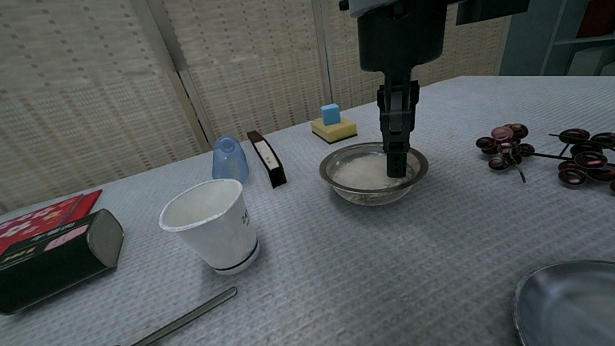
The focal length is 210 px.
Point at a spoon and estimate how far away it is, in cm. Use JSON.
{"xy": [182, 321], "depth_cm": 17.9}
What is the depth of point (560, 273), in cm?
15.4
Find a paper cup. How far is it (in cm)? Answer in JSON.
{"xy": [215, 238], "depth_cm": 18.5}
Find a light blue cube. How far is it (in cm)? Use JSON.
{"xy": [328, 118], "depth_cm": 47.4}
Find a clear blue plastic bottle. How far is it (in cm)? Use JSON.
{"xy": [232, 162], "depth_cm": 34.9}
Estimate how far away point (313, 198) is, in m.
0.303
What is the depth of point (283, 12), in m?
0.643
